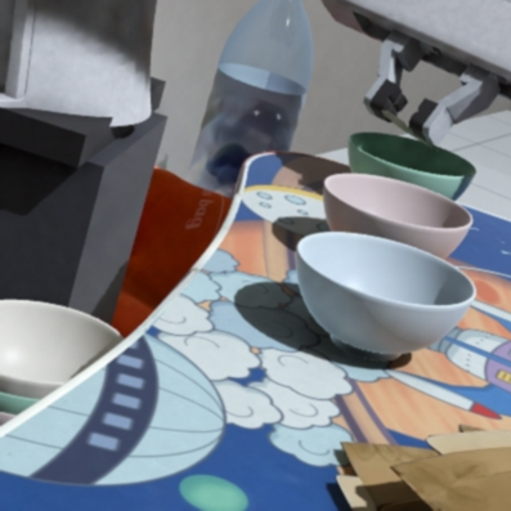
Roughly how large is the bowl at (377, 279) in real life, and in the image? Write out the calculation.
Physical span ≈ 6.7 cm
Edge pixels: (296, 271), (456, 325)
Span in the image = √((456 − 296)² + (325 − 271)²) = 169 px
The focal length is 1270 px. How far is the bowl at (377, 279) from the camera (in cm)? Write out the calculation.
Distance = focal length × physical span / span in the image = 1270 × 6.7 / 169 = 50.3 cm
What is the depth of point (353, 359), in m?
0.508
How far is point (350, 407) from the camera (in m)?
0.466
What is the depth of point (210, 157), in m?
1.262
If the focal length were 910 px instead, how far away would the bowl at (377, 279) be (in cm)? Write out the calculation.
Distance = focal length × physical span / span in the image = 910 × 6.7 / 169 = 36.1 cm
